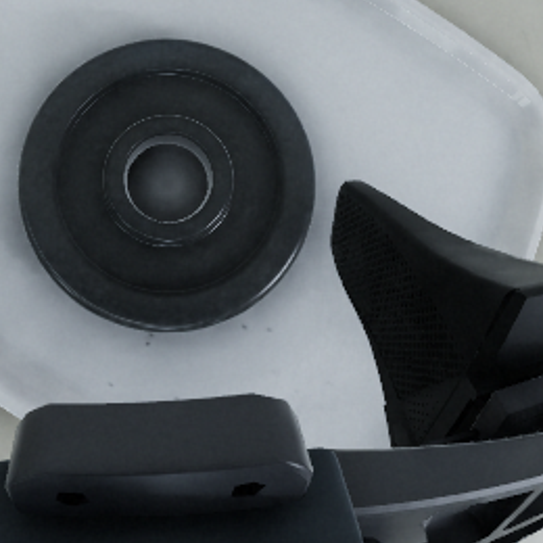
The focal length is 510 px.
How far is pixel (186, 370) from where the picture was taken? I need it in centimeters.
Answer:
The camera is separated from pixel (186, 370) by 16.1 centimetres.
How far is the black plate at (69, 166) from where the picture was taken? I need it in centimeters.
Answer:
The camera is separated from the black plate at (69, 166) by 14.0 centimetres.
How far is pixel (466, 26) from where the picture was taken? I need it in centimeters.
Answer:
The camera is separated from pixel (466, 26) by 19.2 centimetres.
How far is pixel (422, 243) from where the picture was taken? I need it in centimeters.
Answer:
The camera is separated from pixel (422, 243) by 9.8 centimetres.
